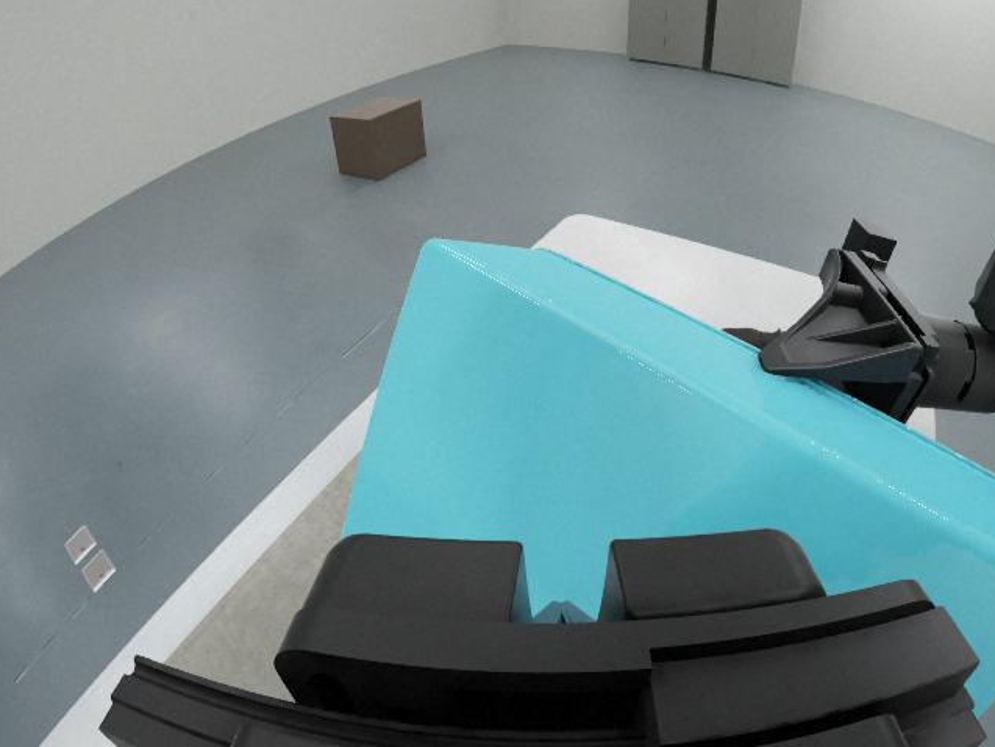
[request] What's the sideways correction so the jaws line up with the spot at pixel (892, 366)? Tell me briefly.
[reply] Roughly 15.3 centimetres to the right.
[request] In the picture from the camera on the wrist, what's the up/down difference between the spot at pixel (892, 366) and the gripper's direction line? Tell me briefly.
[reply] A correction of 4.2 centimetres up.
[request] How far apart are the jaw tips and the spot at pixel (364, 497)? Tell me briefly.
[reply] approx 16.4 centimetres
[request] Seen from my wrist camera, is the spot at pixel (142, 638) above or below my line, and how far? Tell me briefly.
[reply] Just 19.6 centimetres down.
